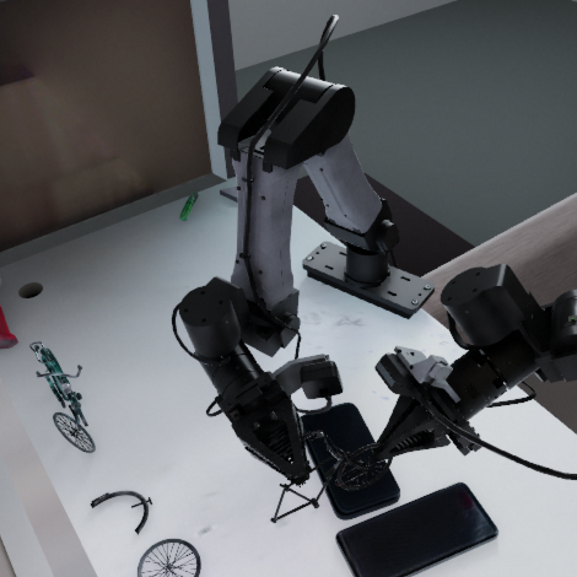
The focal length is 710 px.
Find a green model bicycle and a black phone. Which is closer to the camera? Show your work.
Green model bicycle: at (57, 371), depth ≈ 88.0 cm
Black phone: at (440, 539), depth ≈ 76.6 cm
Depths: 76.6 < 88.0
Closer to the camera: black phone
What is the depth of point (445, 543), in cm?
76.3
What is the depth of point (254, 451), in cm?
74.6
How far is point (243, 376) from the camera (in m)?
0.784
